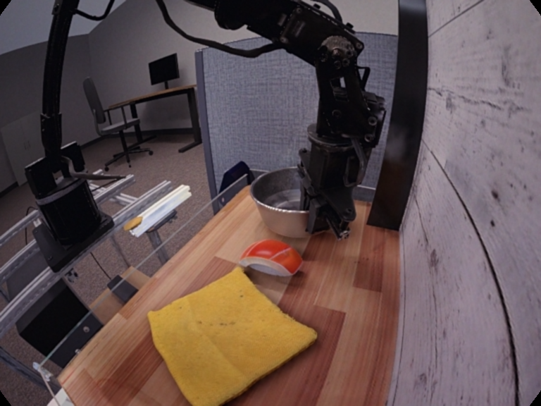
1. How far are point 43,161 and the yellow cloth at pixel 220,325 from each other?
approx. 310 mm
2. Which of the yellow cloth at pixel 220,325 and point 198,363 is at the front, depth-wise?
point 198,363
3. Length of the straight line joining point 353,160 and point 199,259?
approx. 187 mm
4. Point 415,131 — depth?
approx. 191 mm
